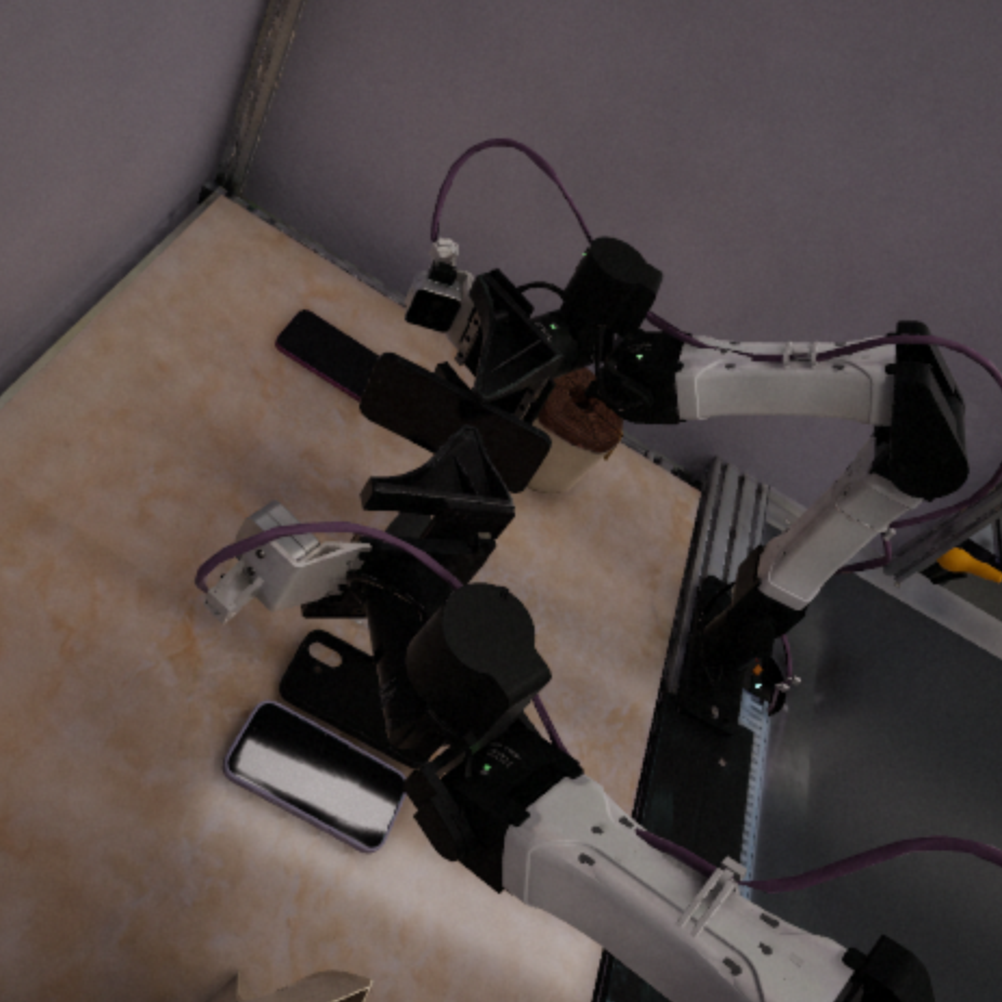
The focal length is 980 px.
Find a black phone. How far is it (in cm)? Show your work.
Pixel: (349, 795)
Edges: (243, 733), (393, 815)
Size in the image = √((393 − 243)² + (815 − 733)²) = 171 px
Real size ≈ 14.5 cm
Depth = focal length × real size / size in the image = 980 × 14.5 / 171 = 83.1 cm
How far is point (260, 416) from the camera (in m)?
1.016
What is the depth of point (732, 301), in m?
1.178
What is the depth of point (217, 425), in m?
0.984
